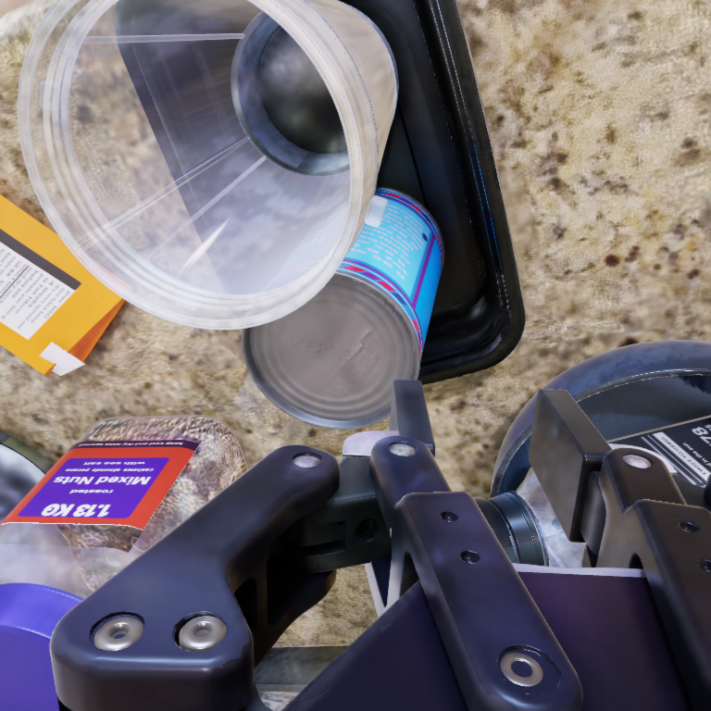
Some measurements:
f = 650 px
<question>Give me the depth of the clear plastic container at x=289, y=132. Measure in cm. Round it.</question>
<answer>Depth: 32 cm.</answer>
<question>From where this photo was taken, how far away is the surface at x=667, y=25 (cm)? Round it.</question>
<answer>Somewhere near 28 cm.</answer>
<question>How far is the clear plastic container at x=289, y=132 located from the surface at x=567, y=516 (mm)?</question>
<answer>247 mm</answer>
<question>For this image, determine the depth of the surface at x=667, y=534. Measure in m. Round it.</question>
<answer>It's roughly 0.09 m from the lens.</answer>
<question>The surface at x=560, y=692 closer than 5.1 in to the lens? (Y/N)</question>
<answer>Y</answer>
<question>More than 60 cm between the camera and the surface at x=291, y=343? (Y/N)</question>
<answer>N</answer>
